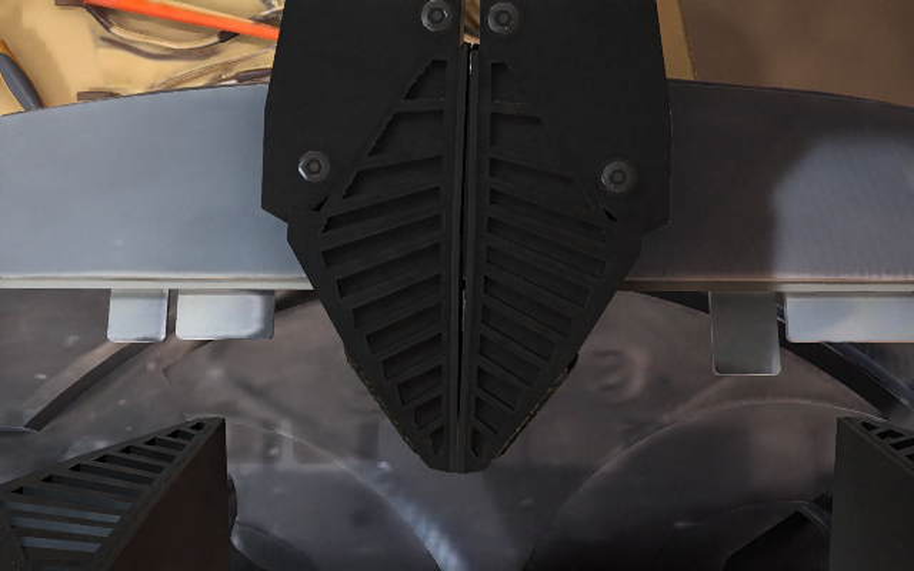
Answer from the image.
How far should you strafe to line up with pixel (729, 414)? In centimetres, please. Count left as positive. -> -4.4
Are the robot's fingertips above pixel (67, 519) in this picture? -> yes
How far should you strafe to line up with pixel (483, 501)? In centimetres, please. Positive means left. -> +0.7
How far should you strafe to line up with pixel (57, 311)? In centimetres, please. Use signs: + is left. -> +9.5
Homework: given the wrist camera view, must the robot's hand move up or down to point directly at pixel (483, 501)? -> down
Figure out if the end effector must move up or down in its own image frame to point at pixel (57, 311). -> up
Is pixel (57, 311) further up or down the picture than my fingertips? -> up
